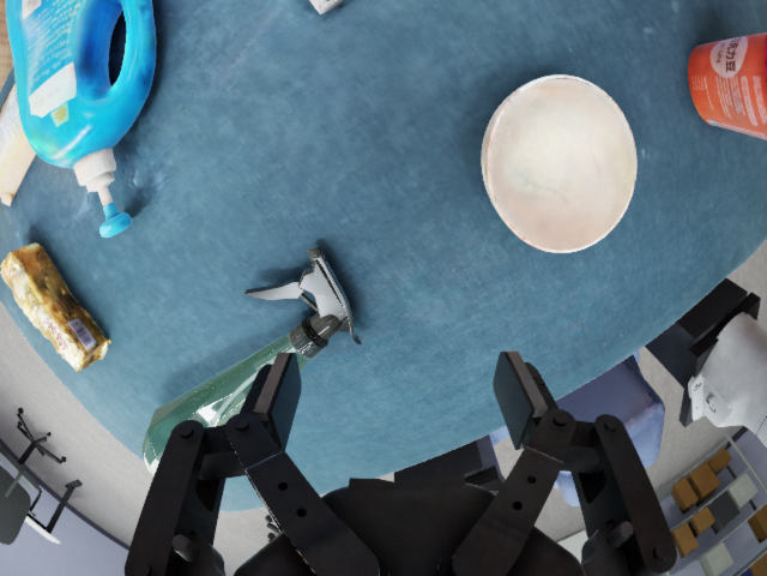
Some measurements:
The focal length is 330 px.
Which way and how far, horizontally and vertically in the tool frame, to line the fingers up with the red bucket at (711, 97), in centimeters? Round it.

Right 30 cm / up 18 cm

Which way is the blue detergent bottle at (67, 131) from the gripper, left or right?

Left

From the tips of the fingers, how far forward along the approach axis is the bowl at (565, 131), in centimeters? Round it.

13 cm

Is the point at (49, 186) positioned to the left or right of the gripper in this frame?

Left

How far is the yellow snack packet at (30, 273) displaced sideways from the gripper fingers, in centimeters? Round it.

Left 38 cm

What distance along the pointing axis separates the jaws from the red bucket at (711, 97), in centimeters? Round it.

11 cm

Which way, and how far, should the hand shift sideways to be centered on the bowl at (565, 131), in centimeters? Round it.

Right 13 cm

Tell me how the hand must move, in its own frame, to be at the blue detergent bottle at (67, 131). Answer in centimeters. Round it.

Left 23 cm / up 13 cm / forward 6 cm

